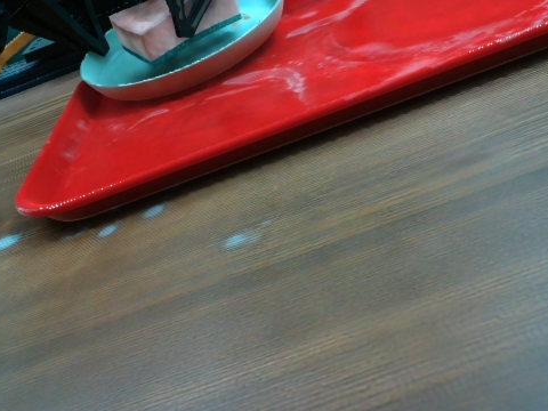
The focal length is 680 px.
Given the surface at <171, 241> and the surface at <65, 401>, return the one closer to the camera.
The surface at <65, 401>.
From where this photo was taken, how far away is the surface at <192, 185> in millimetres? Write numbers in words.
Three hundred eighty-one millimetres.
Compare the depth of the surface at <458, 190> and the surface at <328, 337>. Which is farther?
The surface at <458, 190>.
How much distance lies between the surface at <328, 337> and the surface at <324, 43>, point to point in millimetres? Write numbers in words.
Three hundred twenty millimetres.
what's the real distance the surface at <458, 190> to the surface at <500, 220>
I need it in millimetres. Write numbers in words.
Thirty-two millimetres.
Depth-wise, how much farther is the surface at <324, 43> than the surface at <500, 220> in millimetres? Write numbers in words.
Two hundred fifty-three millimetres.
